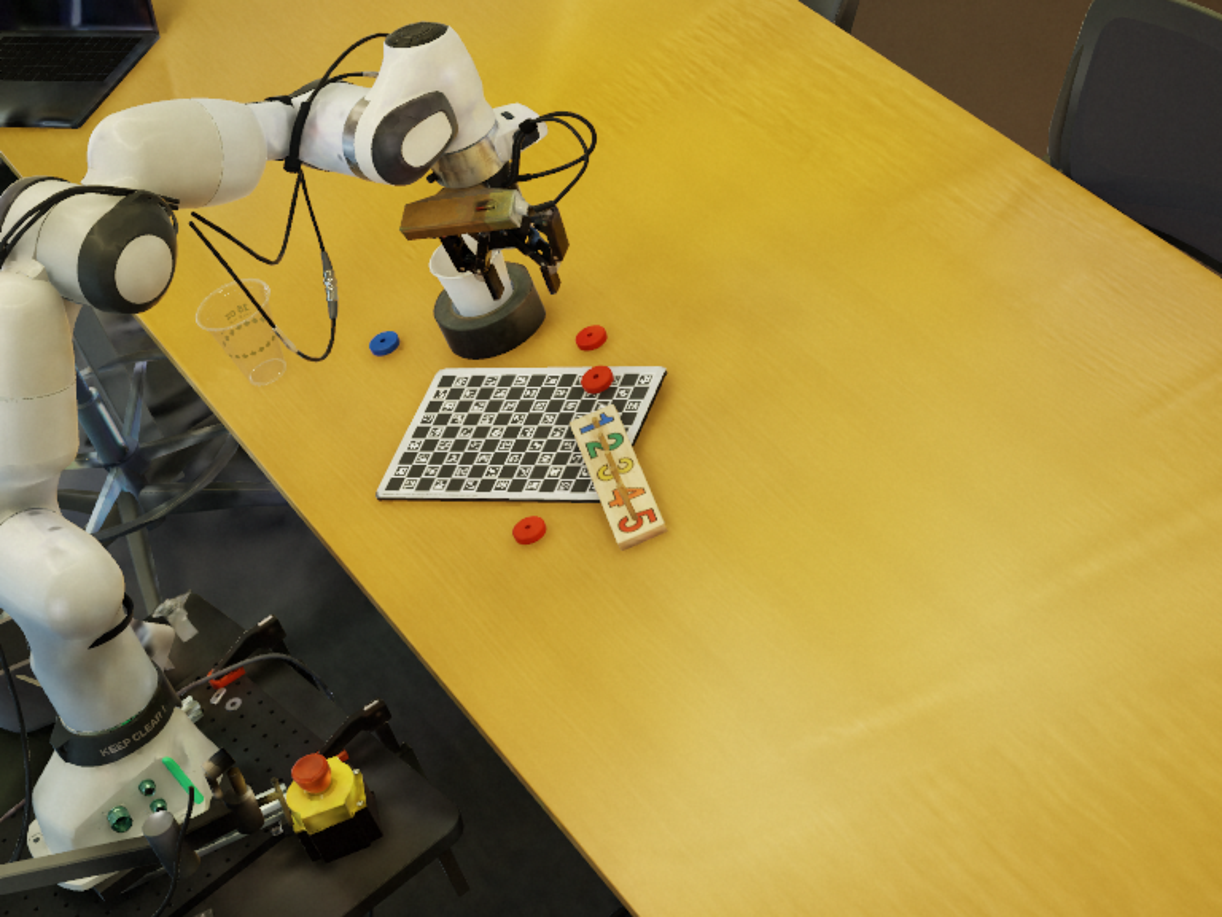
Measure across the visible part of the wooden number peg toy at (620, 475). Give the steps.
Physical size ≈ 5.4 cm
Edges: (595, 486), (641, 467)
Size in pixels = sqrt((641 - 595)^2 + (486 - 467)^2) = 50 px
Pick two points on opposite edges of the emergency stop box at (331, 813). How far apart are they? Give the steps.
Physical size ≈ 10.1 cm
Edges: (291, 786), (372, 840)
Size in pixels = sqrt((372 - 291)^2 + (840 - 786)^2) = 97 px
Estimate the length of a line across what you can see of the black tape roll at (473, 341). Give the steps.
Physical size ≈ 11.9 cm
Edges: (444, 334), (537, 292)
Size in pixels = sqrt((537 - 444)^2 + (334 - 292)^2) = 102 px
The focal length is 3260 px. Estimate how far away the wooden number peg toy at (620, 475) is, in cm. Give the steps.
Depth = focal length * physical size / size in pixels = 3260 * 5.4 / 50 = 352.1 cm
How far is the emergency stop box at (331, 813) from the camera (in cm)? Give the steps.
Depth = focal length * physical size / size in pixels = 3260 * 10.1 / 97 = 339.4 cm
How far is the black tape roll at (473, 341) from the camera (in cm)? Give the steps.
Depth = focal length * physical size / size in pixels = 3260 * 11.9 / 102 = 380.3 cm
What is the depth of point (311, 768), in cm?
333.9
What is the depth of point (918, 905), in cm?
292.6
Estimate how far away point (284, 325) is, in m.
4.004
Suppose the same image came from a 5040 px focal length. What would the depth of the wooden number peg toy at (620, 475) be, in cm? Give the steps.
Depth = focal length * physical size / size in pixels = 5040 * 5.4 / 50 = 544.3 cm
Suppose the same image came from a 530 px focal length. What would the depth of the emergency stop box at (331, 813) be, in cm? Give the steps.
Depth = focal length * physical size / size in pixels = 530 * 10.1 / 97 = 55.2 cm
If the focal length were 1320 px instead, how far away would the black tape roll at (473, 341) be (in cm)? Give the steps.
Depth = focal length * physical size / size in pixels = 1320 * 11.9 / 102 = 154.0 cm
